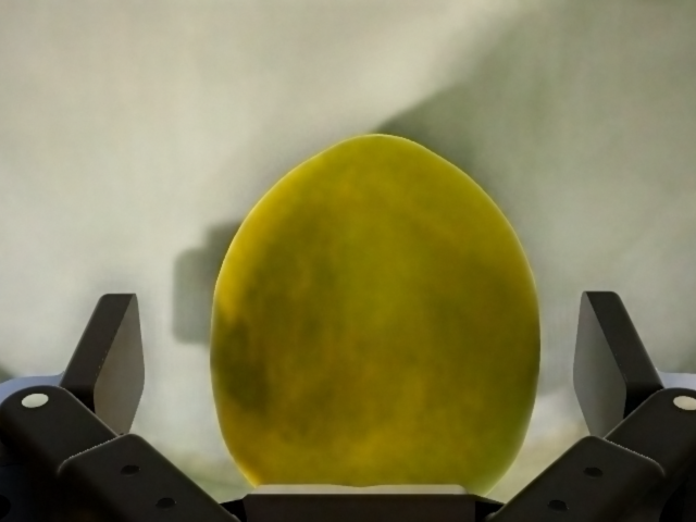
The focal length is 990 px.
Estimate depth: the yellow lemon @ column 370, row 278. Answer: About 0.157 m
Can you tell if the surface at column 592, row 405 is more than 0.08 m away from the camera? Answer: Yes
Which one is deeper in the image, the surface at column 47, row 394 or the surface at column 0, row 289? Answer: The surface at column 0, row 289
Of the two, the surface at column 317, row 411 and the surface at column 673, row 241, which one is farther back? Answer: The surface at column 673, row 241
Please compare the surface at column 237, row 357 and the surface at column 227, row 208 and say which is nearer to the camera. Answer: The surface at column 237, row 357
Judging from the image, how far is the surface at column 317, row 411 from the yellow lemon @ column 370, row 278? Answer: About 0.024 m
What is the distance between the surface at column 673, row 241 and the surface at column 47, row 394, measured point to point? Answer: About 0.143 m
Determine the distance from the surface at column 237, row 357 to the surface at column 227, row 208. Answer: About 0.048 m
